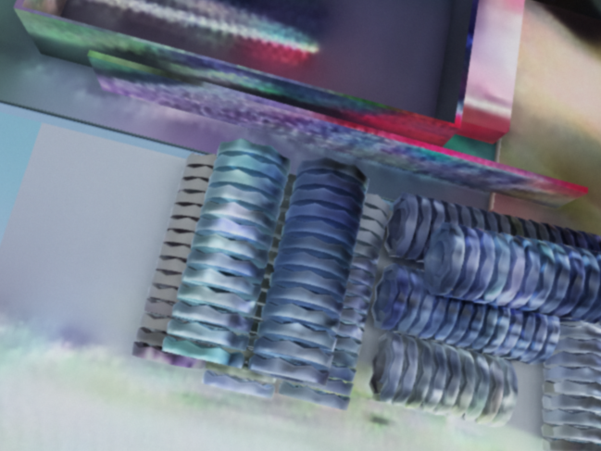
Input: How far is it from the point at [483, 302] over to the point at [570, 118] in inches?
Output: 11.3 in.
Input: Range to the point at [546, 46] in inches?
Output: 23.8 in.
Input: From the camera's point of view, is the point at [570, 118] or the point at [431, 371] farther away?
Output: The point at [570, 118].
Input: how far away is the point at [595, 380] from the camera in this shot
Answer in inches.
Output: 17.5 in.
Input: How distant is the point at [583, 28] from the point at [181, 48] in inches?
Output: 18.4 in.
